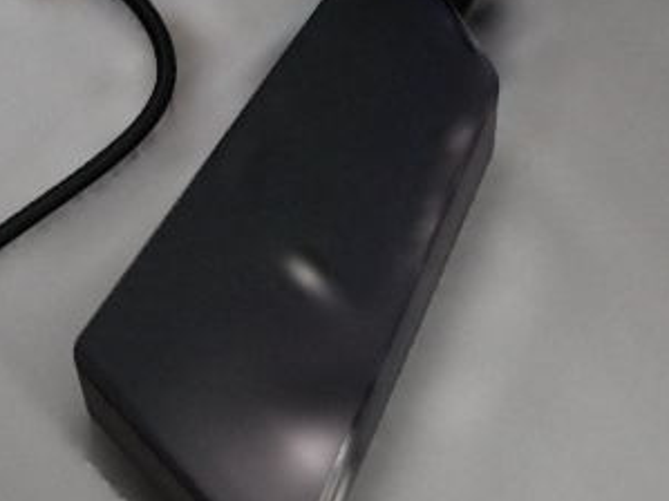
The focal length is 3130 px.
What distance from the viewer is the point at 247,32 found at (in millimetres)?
636

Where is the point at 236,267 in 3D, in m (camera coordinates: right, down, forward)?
(-0.018, 0.003, 0.583)

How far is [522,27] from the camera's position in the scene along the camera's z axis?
63.5 centimetres

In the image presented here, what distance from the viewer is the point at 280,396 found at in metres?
0.573

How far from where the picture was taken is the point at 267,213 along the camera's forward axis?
587mm

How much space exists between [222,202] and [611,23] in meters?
0.098

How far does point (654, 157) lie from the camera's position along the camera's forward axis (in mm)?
624

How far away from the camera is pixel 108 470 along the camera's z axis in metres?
0.601

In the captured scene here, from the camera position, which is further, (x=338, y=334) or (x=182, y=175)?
(x=182, y=175)

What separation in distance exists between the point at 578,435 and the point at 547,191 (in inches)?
2.03

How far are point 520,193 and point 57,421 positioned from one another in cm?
10.2

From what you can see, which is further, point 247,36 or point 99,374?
point 247,36

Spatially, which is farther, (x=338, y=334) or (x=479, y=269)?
(x=479, y=269)

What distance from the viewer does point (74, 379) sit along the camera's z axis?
1.994ft

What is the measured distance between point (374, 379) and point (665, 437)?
0.209ft

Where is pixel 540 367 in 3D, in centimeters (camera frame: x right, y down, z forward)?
(4.0, 2.3, 60.7)

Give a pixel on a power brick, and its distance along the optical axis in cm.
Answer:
(379, 128), 59.4 cm

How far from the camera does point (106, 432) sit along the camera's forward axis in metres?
0.600
